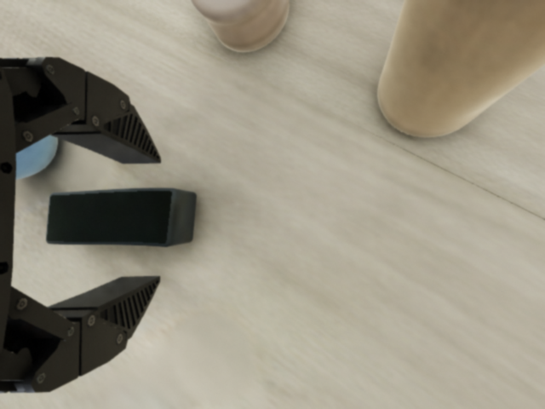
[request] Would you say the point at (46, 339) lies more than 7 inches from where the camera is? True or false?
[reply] false
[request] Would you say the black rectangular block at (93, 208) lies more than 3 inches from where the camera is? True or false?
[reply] true
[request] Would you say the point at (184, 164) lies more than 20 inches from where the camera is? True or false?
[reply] false
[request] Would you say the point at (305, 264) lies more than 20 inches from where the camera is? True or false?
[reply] false
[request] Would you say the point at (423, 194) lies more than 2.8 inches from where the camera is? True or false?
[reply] true
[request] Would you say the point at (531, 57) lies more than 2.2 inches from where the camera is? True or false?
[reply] true
